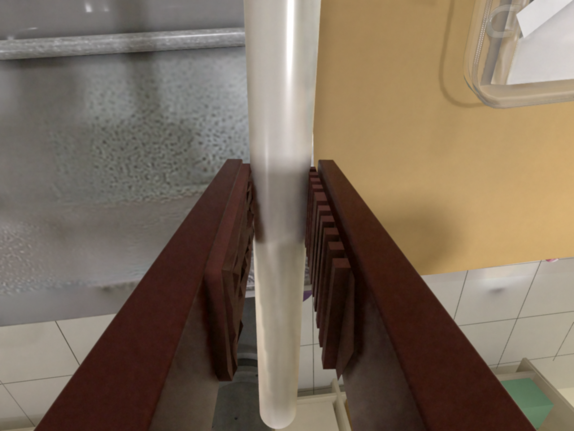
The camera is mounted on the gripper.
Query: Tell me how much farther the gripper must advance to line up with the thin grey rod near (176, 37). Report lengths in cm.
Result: Approximately 13.2 cm
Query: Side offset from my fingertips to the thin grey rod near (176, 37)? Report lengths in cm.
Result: Left by 5.9 cm
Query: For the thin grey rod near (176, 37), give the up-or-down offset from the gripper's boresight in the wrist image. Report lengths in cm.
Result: Up by 4.4 cm
